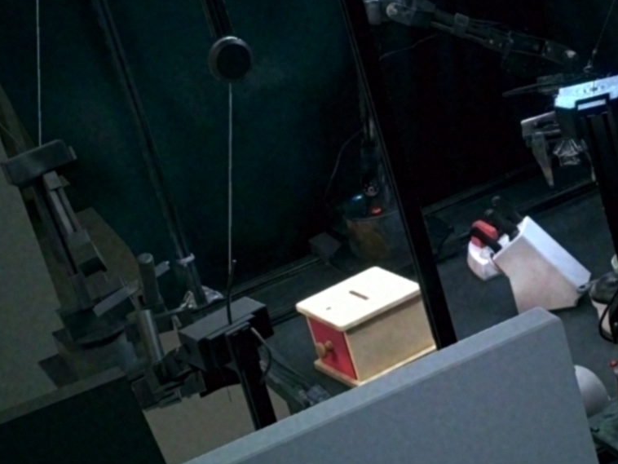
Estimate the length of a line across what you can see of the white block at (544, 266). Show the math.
Actual size ≈ 11.1 cm
Opposite edges: (514, 299), (562, 247)
Size in the image = sqrt((562 - 514)^2 + (299 - 247)^2) = 71 px
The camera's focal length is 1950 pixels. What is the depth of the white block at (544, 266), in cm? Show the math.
Distance = focal length * actual size / size in the image = 1950 * 11.1 / 71 = 304.9 cm
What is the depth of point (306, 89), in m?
3.448
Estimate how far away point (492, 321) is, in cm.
300.8
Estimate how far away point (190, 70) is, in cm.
325.5
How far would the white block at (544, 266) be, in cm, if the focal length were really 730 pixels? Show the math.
Distance = focal length * actual size / size in the image = 730 * 11.1 / 71 = 114.1 cm
